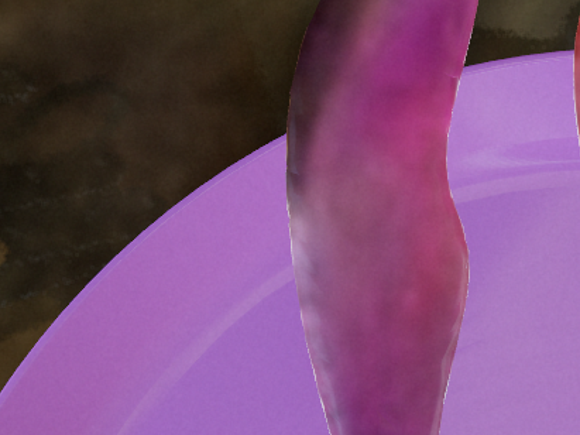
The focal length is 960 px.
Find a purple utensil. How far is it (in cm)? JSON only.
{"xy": [371, 263], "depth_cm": 11.6}
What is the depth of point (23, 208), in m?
0.142
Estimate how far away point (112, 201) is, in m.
0.142
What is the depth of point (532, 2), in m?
0.148
